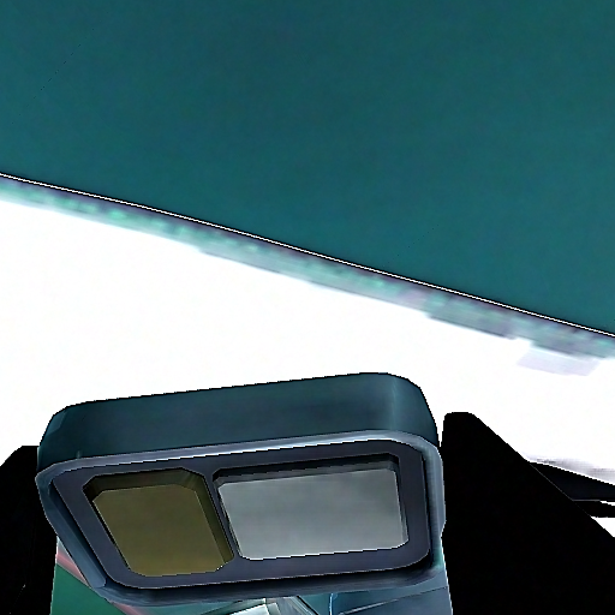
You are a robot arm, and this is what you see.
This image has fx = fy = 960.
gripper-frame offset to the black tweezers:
8 centimetres to the right, 8 centimetres down and 7 centimetres forward
